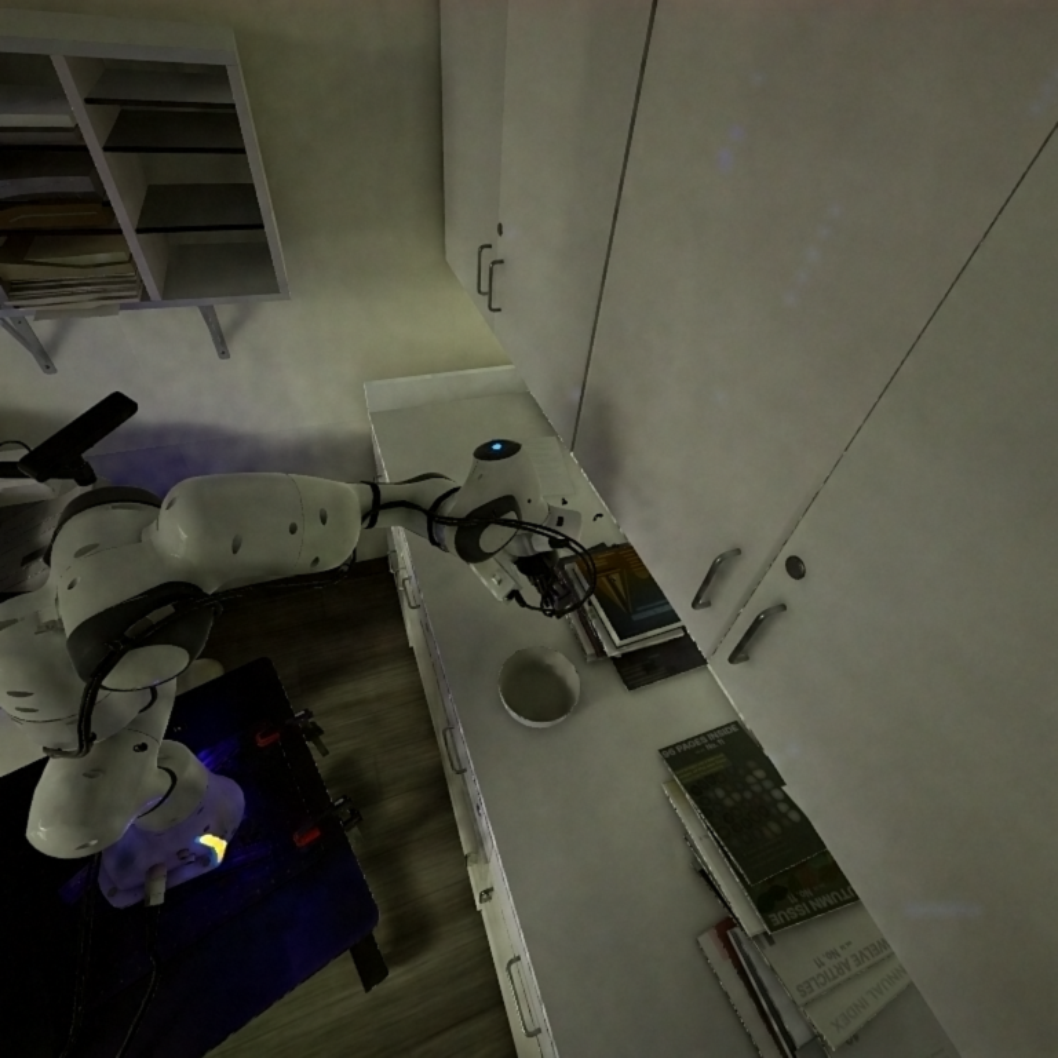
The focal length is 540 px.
Looking at the door near (467, 163) and the dark magazine near (814, 882), what sits nearer the lens is the dark magazine.
The white bowl near (537, 682) is approximately 170 millimeters in width.
Of the white bowl near (537, 682) and the cabinet door near (548, 119), the more distant from the viewpoint is the white bowl.
The real-world distance between the door near (467, 163) and the white bowl near (537, 682) is approximately 1157 millimeters.
